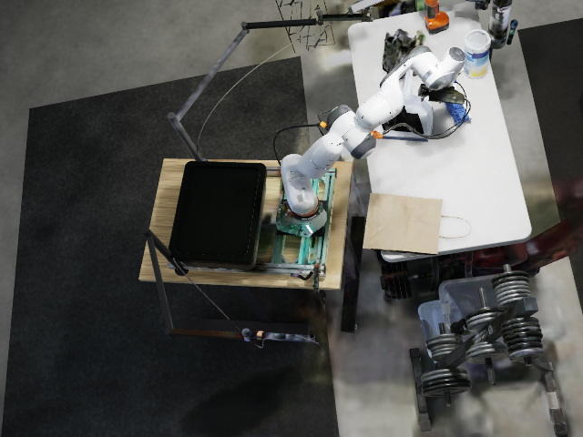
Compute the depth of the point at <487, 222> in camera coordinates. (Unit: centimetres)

300

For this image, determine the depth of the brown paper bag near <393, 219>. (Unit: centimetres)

307

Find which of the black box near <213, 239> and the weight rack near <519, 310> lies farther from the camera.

black box

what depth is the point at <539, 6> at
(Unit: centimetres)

442

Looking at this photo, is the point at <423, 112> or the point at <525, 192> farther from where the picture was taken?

point at <525, 192>

